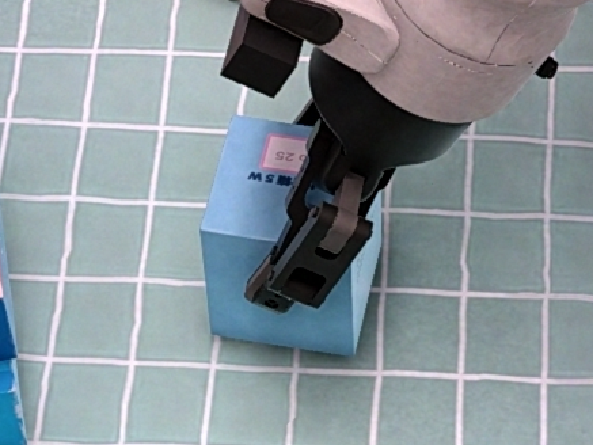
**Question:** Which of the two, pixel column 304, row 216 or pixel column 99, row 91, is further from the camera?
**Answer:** Pixel column 99, row 91.

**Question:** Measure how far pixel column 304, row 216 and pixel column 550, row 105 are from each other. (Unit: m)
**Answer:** 0.23 m.

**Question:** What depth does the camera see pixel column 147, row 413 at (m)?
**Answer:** 1.34 m.

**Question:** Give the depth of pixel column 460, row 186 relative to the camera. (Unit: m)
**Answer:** 1.41 m.

